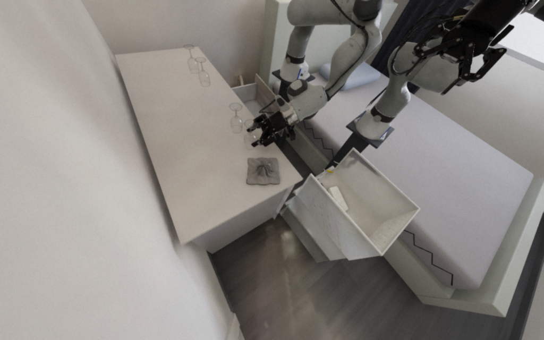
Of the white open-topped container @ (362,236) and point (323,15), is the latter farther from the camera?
yes
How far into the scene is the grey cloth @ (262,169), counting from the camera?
~648 millimeters
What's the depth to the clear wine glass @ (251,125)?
~650 millimeters
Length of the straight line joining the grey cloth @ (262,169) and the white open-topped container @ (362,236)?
~472 millimeters
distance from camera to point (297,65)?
~990 millimeters
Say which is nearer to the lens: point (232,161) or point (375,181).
point (232,161)
